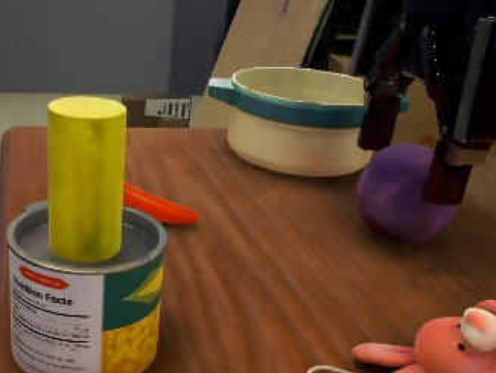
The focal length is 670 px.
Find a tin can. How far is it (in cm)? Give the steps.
Pixel: (79, 321)
Edge pixels: (10, 320), (157, 321)
Apparent size = √((157 − 10)² + (321 − 320)²) = 147 px
True size ≈ 6.0 cm
Distance from the camera = focal length × true size / apparent size = 670 × 6.0 / 147 = 27.3 cm
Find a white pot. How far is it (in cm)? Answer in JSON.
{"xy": [312, 125], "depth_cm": 49.1}
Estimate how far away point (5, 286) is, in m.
0.34
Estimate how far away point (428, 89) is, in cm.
36.0
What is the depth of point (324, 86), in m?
0.59
